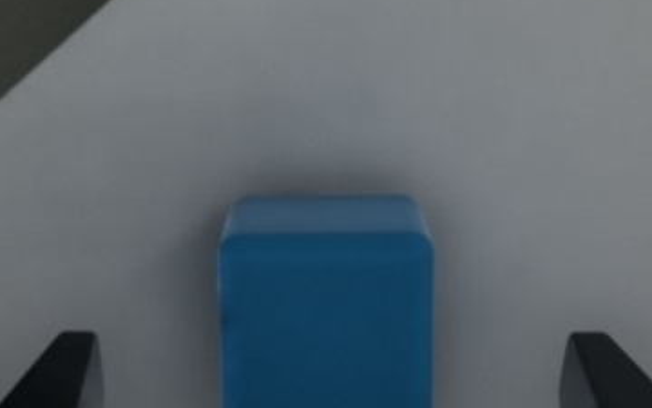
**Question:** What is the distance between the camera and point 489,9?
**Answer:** about 18 centimeters

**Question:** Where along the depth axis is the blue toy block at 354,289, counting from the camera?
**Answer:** about 16 centimeters

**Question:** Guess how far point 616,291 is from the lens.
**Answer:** about 18 centimeters

